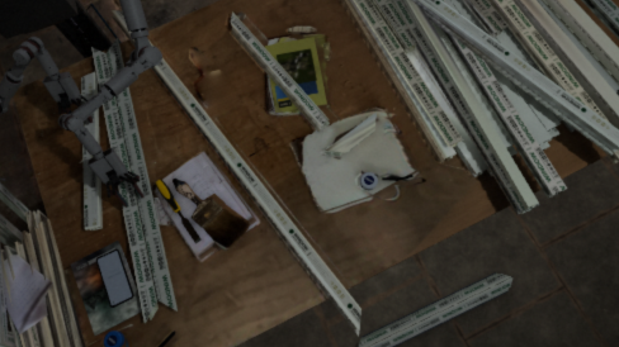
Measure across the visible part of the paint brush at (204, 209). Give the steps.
Real size ≈ 11.2 cm
Opposite edges: (194, 220), (217, 197)
Size in the image = √((217 − 194)² + (220 − 197)²) = 33 px
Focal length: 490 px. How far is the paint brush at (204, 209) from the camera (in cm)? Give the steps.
Distance = focal length × real size / size in the image = 490 × 11.2 / 33 = 166.3 cm
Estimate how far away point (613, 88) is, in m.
1.687
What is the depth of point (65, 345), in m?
1.611
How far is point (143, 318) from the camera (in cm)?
157.6
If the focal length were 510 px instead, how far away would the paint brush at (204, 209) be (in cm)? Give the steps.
Distance = focal length × real size / size in the image = 510 × 11.2 / 33 = 173.1 cm
